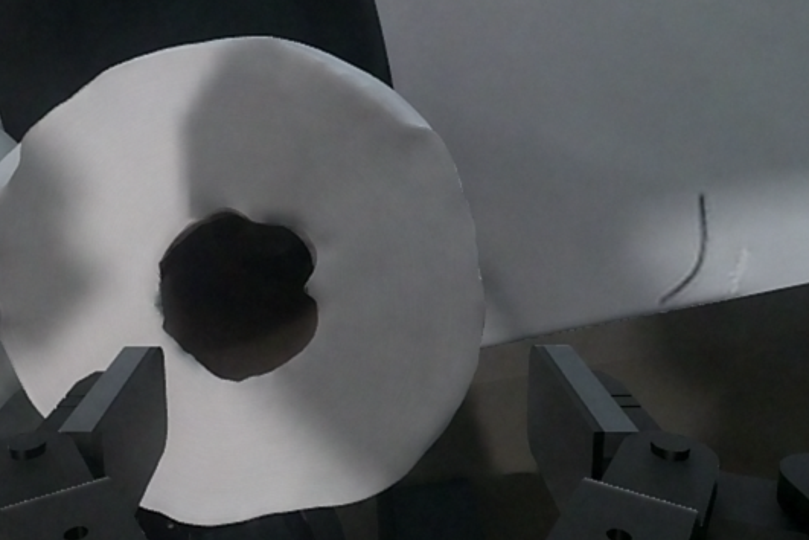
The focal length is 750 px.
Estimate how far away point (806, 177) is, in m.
0.288
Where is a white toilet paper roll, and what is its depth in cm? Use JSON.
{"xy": [84, 218], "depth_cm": 19.2}
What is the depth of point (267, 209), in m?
0.191
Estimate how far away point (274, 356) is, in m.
0.215
